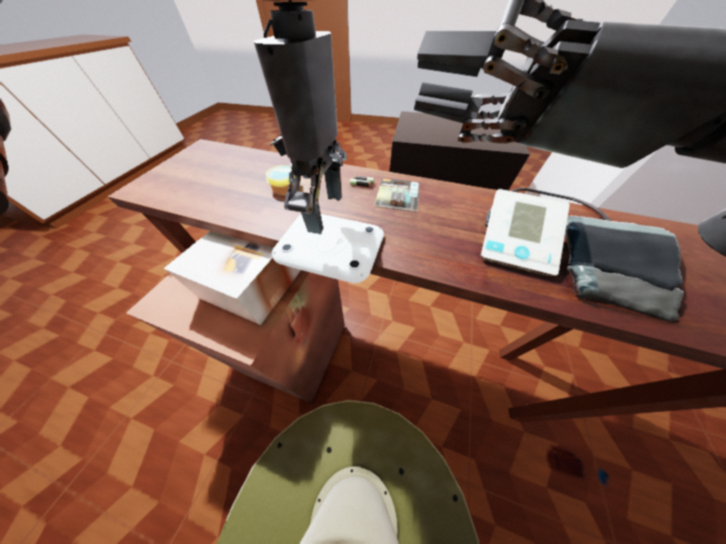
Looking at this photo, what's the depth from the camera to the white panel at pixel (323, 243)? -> 0.379 meters from the camera.
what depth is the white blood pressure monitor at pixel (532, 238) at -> 0.364 meters.
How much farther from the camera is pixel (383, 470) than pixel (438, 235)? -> 0.117 meters.
